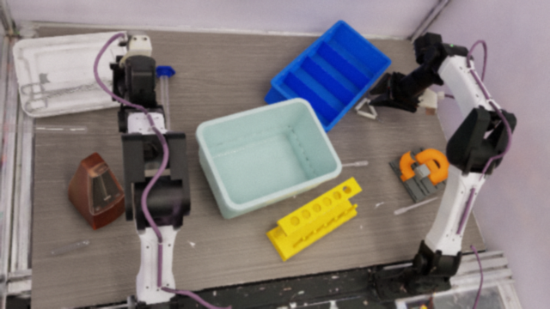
Input: Teleop here, how wide is the pale green plastic tub at (254, 170) so I can set the jaws? Give it in metres.
Output: 0.292 meters
Input: Which is closest to the camera between the white plastic tray at (66, 67) and the blue divided box at (345, 65)?
Output: the white plastic tray
